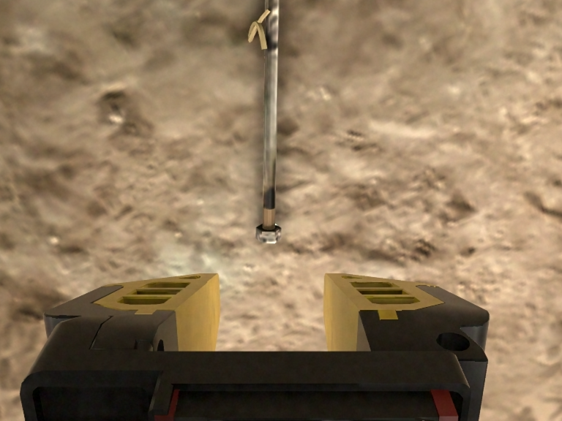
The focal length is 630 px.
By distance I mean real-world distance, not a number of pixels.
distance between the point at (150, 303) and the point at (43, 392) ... 0.04 m.
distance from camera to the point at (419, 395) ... 0.10 m.
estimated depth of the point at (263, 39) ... 0.23 m.
